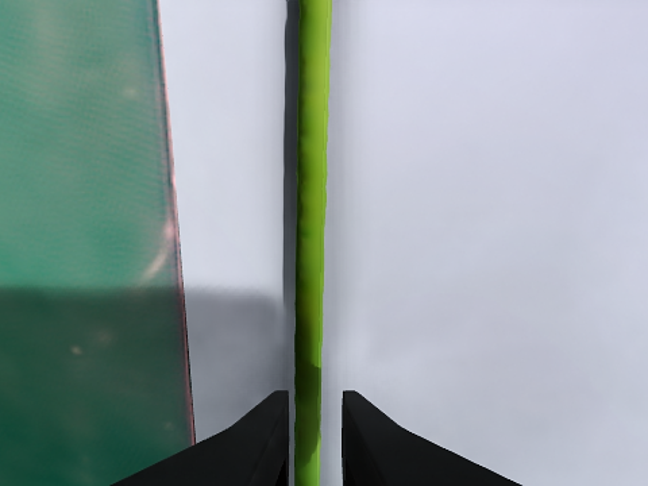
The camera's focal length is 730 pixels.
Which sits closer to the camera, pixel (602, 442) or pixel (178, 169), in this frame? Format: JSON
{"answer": "pixel (178, 169)"}
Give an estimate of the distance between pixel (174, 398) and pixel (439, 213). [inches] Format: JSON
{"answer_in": 3}
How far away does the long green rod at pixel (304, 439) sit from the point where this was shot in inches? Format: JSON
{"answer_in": 6}
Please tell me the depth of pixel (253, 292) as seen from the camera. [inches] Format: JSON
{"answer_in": 6}
